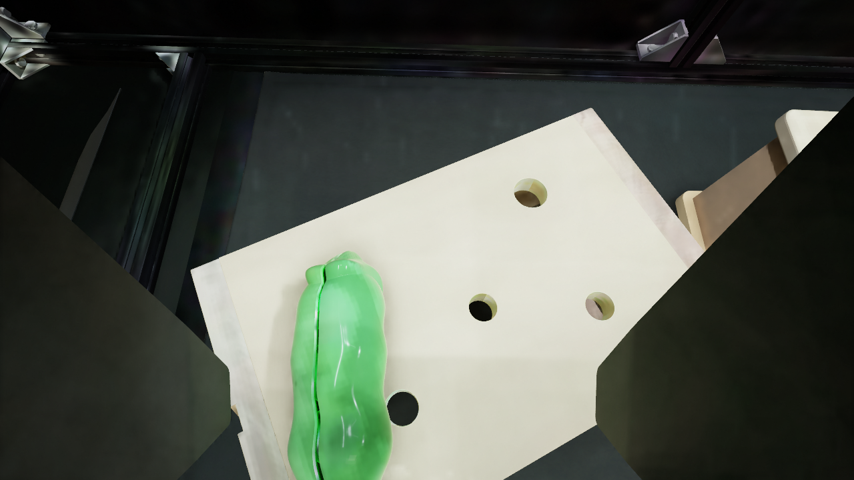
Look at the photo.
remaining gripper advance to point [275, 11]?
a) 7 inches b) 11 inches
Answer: b) 11 inches
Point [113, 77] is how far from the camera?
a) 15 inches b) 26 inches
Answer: a) 15 inches
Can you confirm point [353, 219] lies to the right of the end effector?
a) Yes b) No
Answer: b) No
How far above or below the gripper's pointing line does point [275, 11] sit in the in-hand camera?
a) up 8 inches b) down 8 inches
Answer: a) up 8 inches
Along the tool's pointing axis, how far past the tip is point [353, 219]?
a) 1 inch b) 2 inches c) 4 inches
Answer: c) 4 inches
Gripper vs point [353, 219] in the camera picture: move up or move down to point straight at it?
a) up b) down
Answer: a) up
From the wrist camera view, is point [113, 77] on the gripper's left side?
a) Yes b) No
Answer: a) Yes
